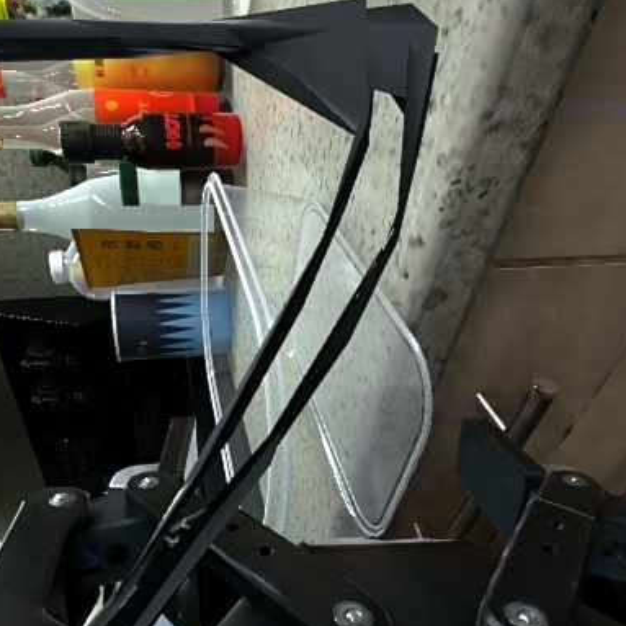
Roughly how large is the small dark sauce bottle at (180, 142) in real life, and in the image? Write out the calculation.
Actual span ≈ 13.2 cm
Edges: (90, 142), (243, 142)
Span in pixels = 243 − 90 = 153 px
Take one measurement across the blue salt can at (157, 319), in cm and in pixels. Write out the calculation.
Actual span ≈ 8.2 cm
Edges: (155, 289), (160, 357)
Span in pixels = √((160 − 155)² + (357 − 289)²) = 68 px
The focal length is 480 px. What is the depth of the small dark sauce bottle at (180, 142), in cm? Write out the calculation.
Distance = focal length × actual span / span in pixels = 480 × 13.2 / 153 = 41.4 cm
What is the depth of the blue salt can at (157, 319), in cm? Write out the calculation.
Distance = focal length × actual span / span in pixels = 480 × 8.2 / 68 = 57.9 cm
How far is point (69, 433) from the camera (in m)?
0.850
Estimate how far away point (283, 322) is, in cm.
8.5
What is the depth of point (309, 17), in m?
0.094
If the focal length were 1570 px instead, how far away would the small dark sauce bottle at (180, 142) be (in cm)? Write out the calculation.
Distance = focal length × actual span / span in pixels = 1570 × 13.2 / 153 = 135.5 cm
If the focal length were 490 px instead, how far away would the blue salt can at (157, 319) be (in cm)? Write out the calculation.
Distance = focal length × actual span / span in pixels = 490 × 8.2 / 68 = 59.1 cm
